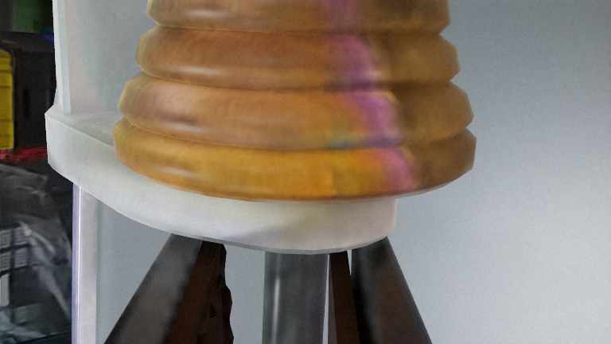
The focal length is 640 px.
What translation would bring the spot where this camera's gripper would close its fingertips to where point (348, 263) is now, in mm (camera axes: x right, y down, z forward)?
(8, -9, -10)

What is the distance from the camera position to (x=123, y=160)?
0.208 ft

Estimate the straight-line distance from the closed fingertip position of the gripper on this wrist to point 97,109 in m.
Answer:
0.04

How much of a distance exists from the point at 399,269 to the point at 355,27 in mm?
25

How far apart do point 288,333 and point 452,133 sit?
3.1cm

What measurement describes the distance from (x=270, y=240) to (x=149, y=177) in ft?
0.05

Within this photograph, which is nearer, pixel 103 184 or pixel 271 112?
pixel 271 112

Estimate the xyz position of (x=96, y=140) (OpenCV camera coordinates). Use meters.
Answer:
(-0.025, -0.004, 0.078)

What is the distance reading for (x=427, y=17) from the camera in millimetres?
60

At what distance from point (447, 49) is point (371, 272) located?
0.077ft

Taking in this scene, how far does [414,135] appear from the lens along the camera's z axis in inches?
2.26

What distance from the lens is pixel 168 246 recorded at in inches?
2.78

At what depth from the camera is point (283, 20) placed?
5.5 cm

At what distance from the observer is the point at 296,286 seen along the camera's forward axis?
7.4 cm

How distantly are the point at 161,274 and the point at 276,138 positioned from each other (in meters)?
0.02

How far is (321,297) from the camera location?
0.08 m

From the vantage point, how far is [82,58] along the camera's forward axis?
0.291 ft

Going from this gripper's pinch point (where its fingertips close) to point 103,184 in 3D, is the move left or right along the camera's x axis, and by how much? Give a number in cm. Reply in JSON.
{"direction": "left", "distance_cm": 2.2}

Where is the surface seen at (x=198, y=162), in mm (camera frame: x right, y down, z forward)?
(-9, -1, 56)

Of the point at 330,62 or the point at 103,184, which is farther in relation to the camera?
the point at 103,184

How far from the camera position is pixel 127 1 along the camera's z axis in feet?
0.30

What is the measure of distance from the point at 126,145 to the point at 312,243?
2.1cm

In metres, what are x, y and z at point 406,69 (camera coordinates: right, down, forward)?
(0.009, -0.009, 0.058)
